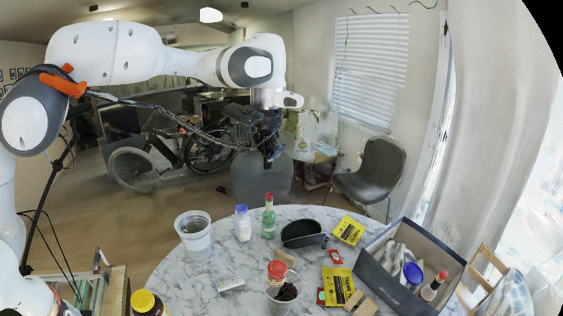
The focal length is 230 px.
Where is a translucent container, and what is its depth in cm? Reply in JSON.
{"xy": [199, 251], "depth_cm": 68.1}
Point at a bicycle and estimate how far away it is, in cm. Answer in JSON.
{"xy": [186, 142], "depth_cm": 235.1}
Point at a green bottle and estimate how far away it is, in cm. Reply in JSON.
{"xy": [268, 227], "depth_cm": 77.2}
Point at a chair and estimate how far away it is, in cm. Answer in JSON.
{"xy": [377, 160], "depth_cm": 173.0}
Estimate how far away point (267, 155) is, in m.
0.59
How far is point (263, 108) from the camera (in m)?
0.51
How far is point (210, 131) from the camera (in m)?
2.38
